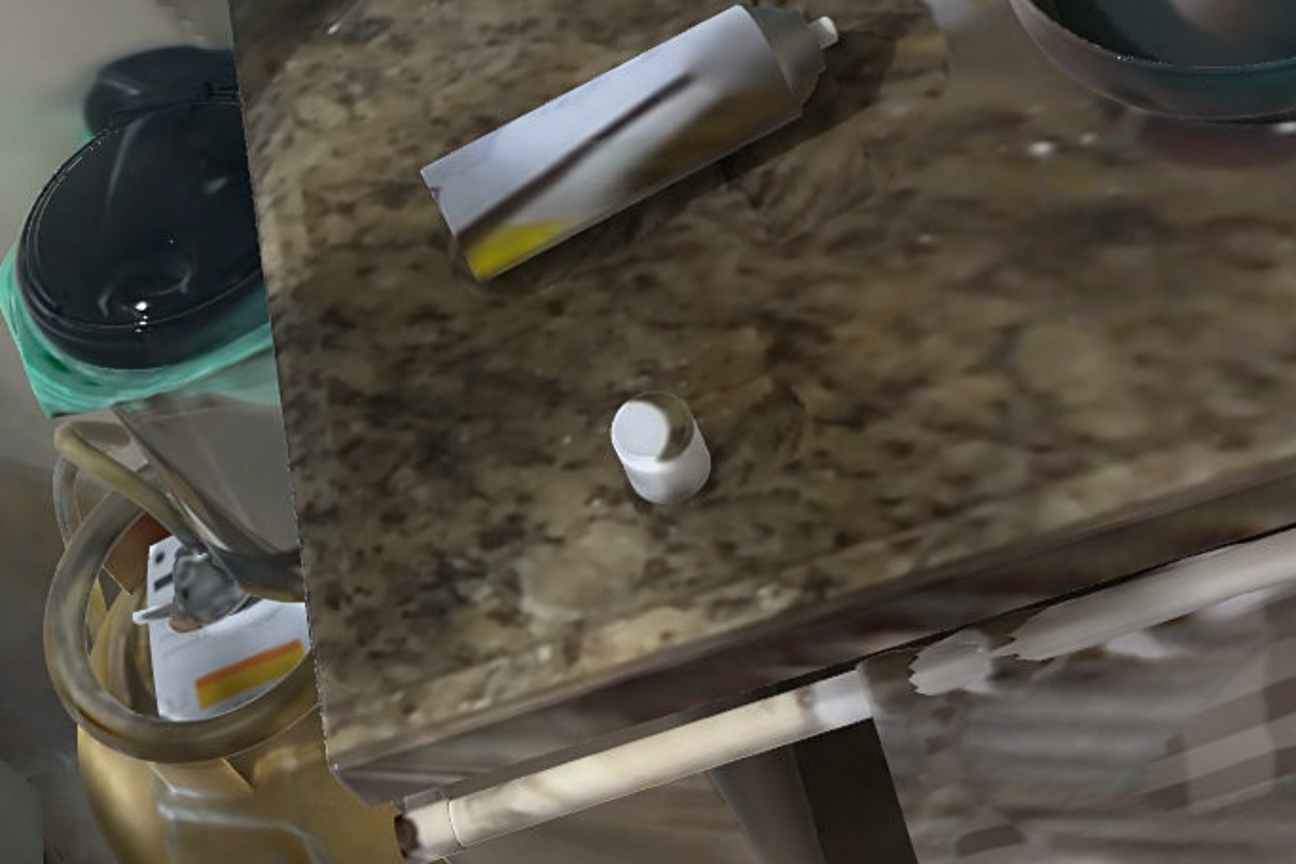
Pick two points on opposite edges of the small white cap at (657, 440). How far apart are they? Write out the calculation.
True size ≈ 4.8 cm
Edge pixels: (638, 396), (684, 499)
Apparent size = √((684 − 638)² + (499 − 396)²) = 113 px
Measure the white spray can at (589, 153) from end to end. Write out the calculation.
True size ≈ 20.1 cm
Edge pixels: (449, 227), (833, 26)
Apparent size = √((833 − 449)² + (227 − 26)²) = 433 px
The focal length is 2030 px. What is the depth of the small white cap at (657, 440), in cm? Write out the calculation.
Depth = focal length × true size ÷ apparent size = 2030 × 4.8 ÷ 113 = 86.2 cm
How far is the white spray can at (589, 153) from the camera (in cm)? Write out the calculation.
Depth = focal length × true size ÷ apparent size = 2030 × 20.1 ÷ 433 = 94.2 cm
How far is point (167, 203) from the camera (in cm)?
118.5
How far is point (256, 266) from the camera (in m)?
1.150
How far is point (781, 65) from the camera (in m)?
0.913
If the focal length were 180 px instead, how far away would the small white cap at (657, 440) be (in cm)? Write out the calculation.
Depth = focal length × true size ÷ apparent size = 180 × 4.8 ÷ 113 = 7.6 cm
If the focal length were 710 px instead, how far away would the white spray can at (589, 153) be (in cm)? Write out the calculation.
Depth = focal length × true size ÷ apparent size = 710 × 20.1 ÷ 433 = 33.0 cm
